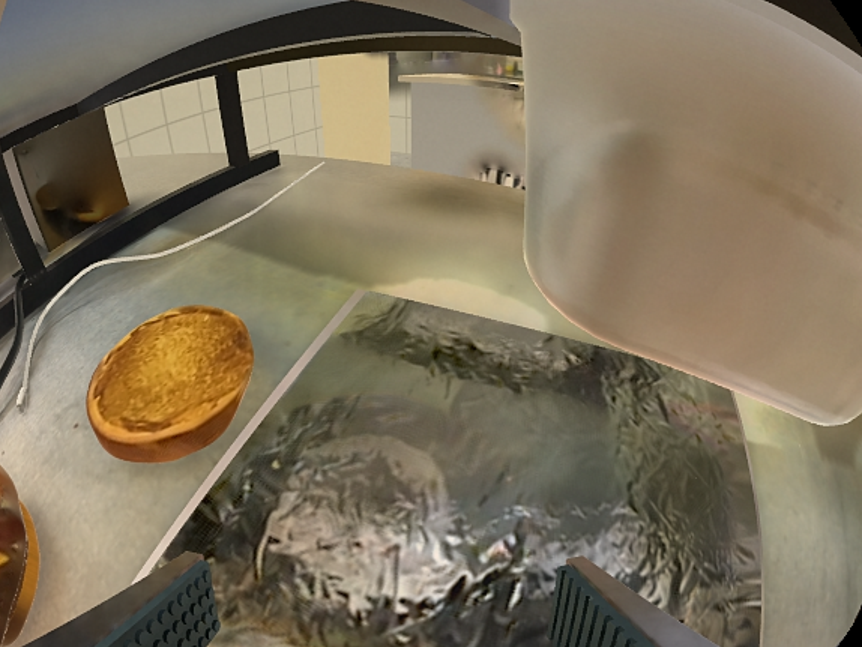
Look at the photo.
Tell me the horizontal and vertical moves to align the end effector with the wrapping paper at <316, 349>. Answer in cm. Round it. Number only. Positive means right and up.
[-5, 8]
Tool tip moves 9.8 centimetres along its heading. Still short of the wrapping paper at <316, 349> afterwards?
yes
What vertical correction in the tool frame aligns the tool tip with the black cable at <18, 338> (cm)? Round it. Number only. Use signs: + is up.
8
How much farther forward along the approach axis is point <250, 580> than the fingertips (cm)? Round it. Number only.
6
